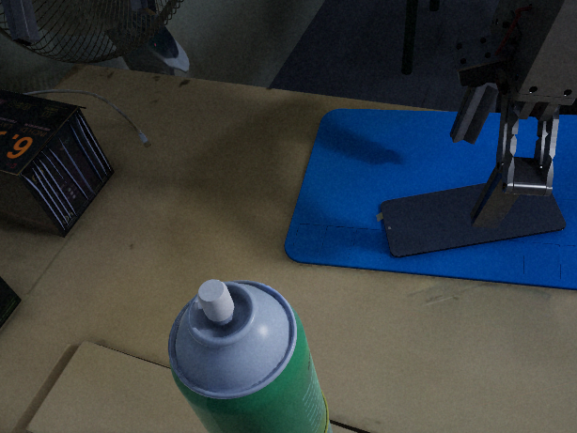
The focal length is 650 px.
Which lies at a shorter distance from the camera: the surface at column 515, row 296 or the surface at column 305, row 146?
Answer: surface at column 515, row 296
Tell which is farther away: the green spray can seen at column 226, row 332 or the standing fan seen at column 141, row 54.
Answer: standing fan
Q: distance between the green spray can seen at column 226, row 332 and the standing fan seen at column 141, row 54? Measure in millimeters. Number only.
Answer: 834
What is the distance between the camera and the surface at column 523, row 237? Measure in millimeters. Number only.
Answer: 550
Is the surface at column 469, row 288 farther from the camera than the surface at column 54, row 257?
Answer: No.
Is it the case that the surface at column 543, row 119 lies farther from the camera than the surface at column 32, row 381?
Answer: No.
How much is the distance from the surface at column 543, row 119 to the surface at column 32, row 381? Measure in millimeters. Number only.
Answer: 456
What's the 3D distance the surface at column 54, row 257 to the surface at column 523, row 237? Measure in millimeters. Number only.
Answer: 439
